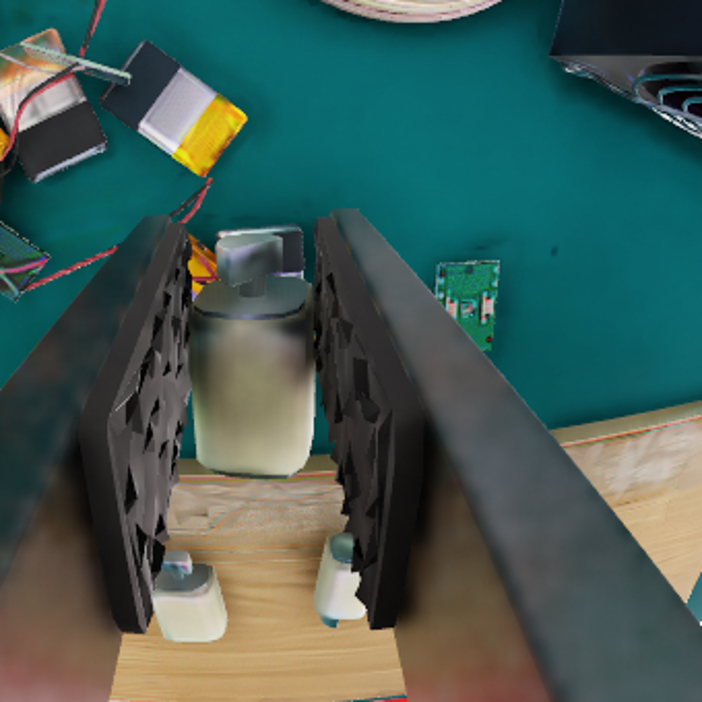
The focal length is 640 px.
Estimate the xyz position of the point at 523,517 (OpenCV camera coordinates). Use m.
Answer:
(0.009, 0.009, 0.031)

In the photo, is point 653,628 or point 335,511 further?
point 335,511

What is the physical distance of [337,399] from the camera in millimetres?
68

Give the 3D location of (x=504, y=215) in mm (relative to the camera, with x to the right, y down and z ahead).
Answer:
(41, -34, 161)

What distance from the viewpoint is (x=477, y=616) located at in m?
0.03

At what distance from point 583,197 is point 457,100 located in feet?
0.15

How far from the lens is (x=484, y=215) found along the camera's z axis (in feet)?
0.53

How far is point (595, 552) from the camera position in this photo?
28 millimetres

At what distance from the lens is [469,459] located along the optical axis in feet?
0.12

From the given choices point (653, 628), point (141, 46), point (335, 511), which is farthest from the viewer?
point (335, 511)

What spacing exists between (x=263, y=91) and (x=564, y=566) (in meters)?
0.13

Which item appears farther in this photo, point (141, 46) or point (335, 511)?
point (335, 511)

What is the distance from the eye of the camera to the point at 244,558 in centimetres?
18.8

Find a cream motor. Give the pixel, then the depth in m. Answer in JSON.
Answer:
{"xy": [271, 349], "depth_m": 0.080}

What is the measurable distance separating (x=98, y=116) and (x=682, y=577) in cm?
26.6

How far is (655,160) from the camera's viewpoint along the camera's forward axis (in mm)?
161

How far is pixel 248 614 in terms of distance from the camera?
199 mm

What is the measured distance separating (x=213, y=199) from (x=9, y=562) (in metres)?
0.13
